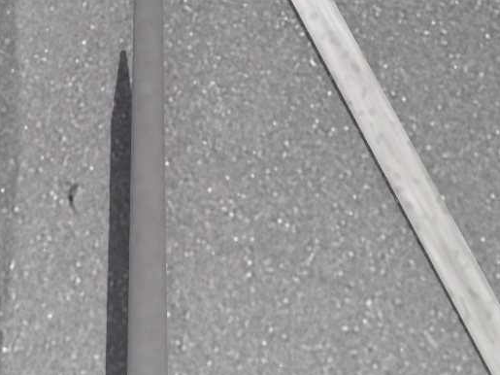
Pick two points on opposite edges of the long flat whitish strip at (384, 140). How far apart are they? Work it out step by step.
Physical size ≈ 1.4 cm
Edges: (370, 148), (404, 129)
Size in the image = √((404 − 370)² + (148 − 129)²) = 39 px
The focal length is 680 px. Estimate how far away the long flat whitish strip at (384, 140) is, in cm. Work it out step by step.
Distance from the camera = focal length × physical size / size in the image = 680 × 1.4 / 39 = 24.4 cm
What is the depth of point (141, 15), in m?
0.18
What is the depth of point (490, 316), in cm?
21.8
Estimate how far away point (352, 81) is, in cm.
23.2
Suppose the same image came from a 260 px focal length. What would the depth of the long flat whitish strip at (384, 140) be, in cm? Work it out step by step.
Distance from the camera = focal length × physical size / size in the image = 260 × 1.4 / 39 = 9.3 cm
